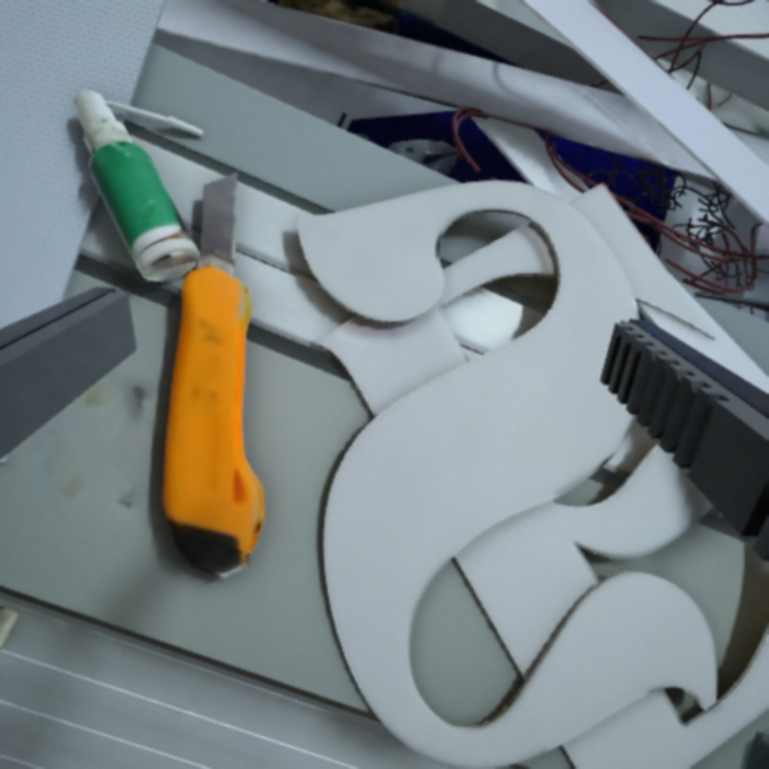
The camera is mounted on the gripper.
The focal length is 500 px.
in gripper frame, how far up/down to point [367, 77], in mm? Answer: The gripper's vertical error to point [367, 77], expressed in its own frame, is 81 mm up.
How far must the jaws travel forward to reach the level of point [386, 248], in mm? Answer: Around 185 mm forward.
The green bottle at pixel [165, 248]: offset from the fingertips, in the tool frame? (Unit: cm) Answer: It's 10.2 cm to the left, 1.0 cm down and 15.0 cm forward in the gripper's frame.
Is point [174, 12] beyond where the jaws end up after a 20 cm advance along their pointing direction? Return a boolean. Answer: true
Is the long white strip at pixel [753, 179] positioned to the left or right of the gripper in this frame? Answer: Hmm, right.
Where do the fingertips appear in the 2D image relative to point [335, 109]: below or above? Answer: The fingertips appear below point [335, 109] in the 2D image.
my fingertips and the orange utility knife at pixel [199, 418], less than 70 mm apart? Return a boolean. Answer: false
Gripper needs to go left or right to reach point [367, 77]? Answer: I'd say left.
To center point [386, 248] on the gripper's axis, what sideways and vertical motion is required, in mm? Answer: The in-plane displacement from the gripper axis to point [386, 248] amounts to 2 mm to the right and 16 mm down.
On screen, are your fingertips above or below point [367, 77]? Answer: The fingertips appear below point [367, 77] in the 2D image.
